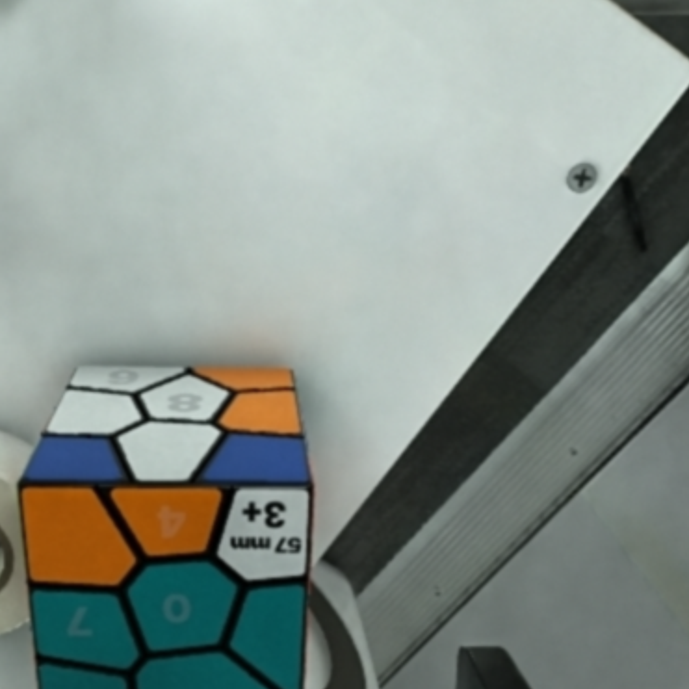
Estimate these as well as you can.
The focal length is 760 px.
Measured from the camera, the closer of the point at [377, 619] and the puzzle cube seen at [194, 595] is the puzzle cube seen at [194, 595].
How much farther the point at [331, 615] is than the point at [91, 93] from the camera: 874 mm.
The segment joining the point at [255, 86] and the puzzle cube seen at [194, 595] has a length of 112 mm.
The point at [91, 93] lies at a distance from the point at [543, 416] of about 1044 mm.
